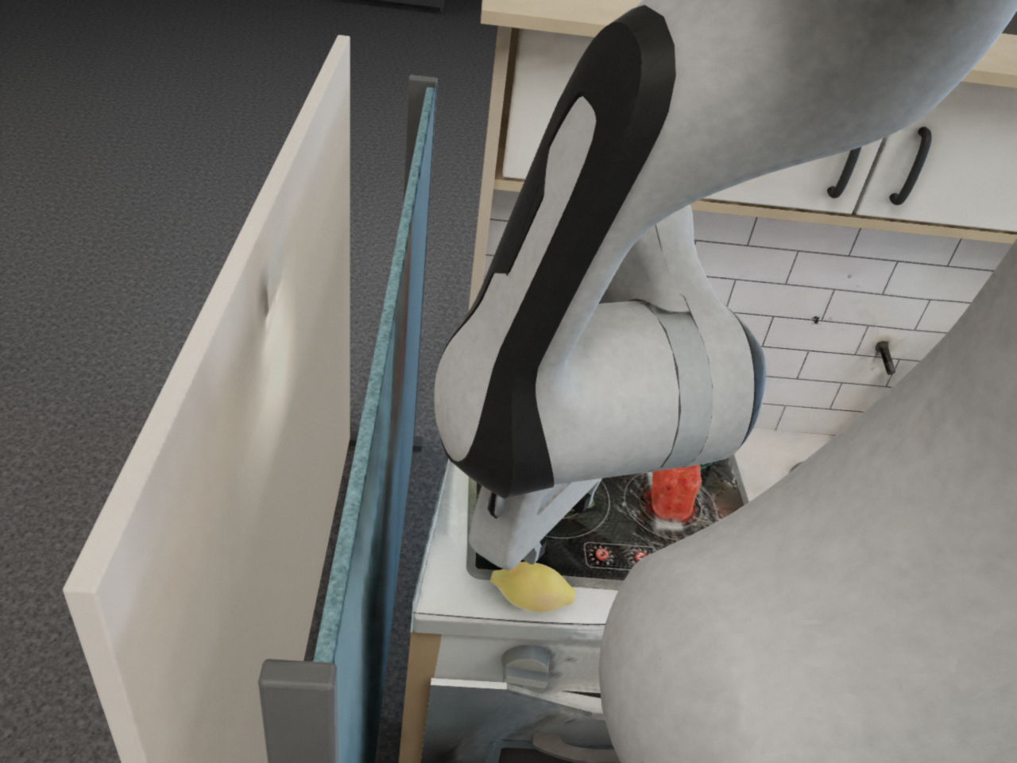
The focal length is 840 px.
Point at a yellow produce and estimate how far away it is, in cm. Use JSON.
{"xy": [534, 588], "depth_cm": 68.7}
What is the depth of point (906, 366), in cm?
88.2
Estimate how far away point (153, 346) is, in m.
1.928
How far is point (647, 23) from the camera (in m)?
0.302
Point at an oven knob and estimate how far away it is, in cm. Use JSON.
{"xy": [535, 664], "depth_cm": 72.2}
